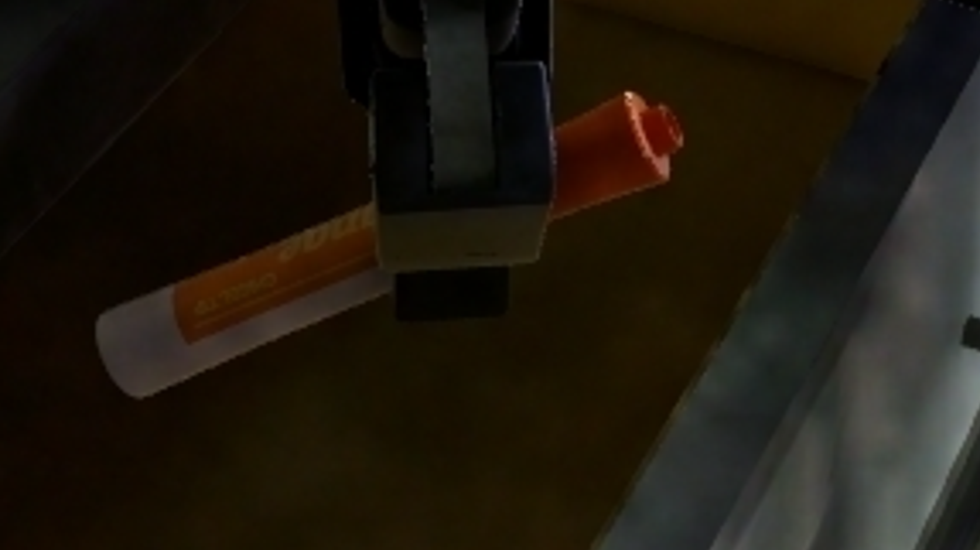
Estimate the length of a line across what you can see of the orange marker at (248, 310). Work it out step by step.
Real span ≈ 1.7 cm
Edge pixels: (229, 263), (262, 344)
Apparent span = √((262 - 229)² + (344 - 263)²) = 87 px
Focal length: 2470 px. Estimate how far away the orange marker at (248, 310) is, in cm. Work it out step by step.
Distance = focal length × real span / apparent span = 2470 × 1.7 / 87 = 48.3 cm
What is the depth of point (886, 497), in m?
0.620
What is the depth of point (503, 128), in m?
0.368
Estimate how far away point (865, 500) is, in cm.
59.6
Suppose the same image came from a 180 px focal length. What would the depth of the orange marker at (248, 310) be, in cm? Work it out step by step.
Distance = focal length × real span / apparent span = 180 × 1.7 / 87 = 3.5 cm
